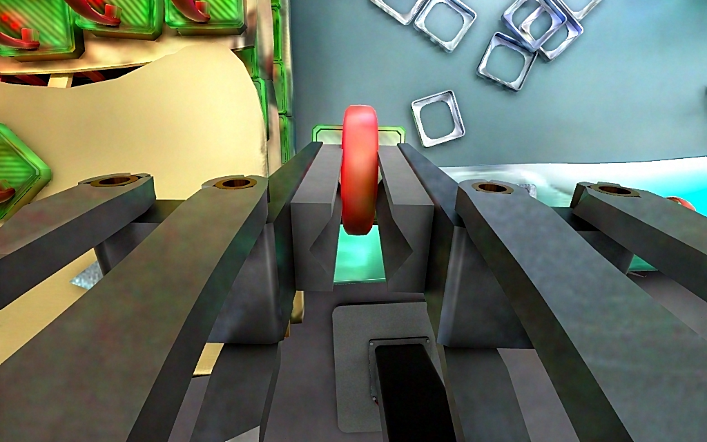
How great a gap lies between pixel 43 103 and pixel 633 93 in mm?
463

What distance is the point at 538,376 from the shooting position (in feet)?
3.554

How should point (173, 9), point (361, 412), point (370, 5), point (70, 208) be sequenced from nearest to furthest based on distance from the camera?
point (70, 208) < point (173, 9) < point (370, 5) < point (361, 412)

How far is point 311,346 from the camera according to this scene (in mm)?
1077

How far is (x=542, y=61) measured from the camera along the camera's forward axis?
0.306m

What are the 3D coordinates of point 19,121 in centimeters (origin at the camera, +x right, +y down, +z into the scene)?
(-19.3, -5.7, 18.7)

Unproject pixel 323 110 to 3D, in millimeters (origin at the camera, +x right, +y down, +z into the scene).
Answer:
(-29, -105, 308)

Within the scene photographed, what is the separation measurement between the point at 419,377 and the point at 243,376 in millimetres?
889

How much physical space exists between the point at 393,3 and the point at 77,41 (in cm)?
24.9

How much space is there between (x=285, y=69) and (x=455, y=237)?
0.285 m

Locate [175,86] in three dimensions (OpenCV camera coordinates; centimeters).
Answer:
(-10.2, -7.7, 18.6)

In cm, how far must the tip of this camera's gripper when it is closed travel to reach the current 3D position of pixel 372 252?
20.2

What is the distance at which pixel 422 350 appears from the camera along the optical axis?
981 millimetres

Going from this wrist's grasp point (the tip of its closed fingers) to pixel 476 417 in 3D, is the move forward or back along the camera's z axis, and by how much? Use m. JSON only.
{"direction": "back", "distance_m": 0.073}

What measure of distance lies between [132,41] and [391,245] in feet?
0.672

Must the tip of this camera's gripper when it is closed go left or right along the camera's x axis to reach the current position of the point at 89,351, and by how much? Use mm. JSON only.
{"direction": "left", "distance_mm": 17}

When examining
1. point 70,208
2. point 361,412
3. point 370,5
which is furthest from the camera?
point 361,412

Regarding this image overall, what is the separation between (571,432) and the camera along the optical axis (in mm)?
1094

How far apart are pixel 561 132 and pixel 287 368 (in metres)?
1.050

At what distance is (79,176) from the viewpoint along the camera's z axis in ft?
0.619

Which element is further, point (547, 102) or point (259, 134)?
point (547, 102)

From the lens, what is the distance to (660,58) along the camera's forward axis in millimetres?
306

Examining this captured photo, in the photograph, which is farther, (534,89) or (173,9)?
(534,89)

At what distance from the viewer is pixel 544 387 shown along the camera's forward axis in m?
1.085

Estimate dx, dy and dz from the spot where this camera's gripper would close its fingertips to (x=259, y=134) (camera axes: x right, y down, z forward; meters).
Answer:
(-0.056, -0.033, 0.070)

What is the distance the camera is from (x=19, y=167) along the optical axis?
179mm

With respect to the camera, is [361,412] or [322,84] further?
[361,412]
